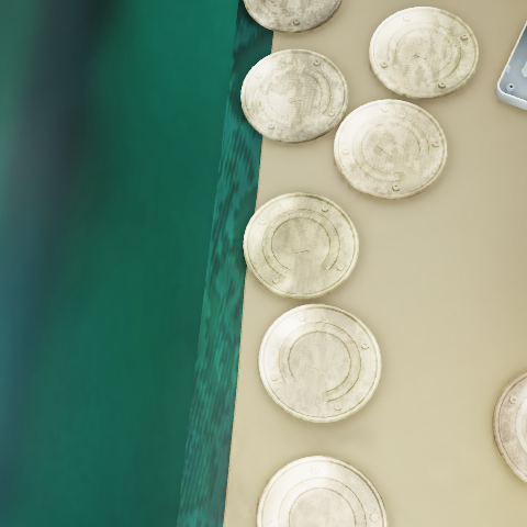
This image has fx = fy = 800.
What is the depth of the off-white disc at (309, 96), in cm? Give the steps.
Real span ≈ 11.4 cm
Endpoints: (240, 96), (348, 96)
Span in pixels = 348 − 240 = 108 px
Depth = focal length × real span ÷ span in pixels = 800 × 11.4 ÷ 108 = 84.4 cm
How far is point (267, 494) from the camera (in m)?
0.728
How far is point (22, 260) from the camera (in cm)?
85.6
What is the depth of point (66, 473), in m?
0.773
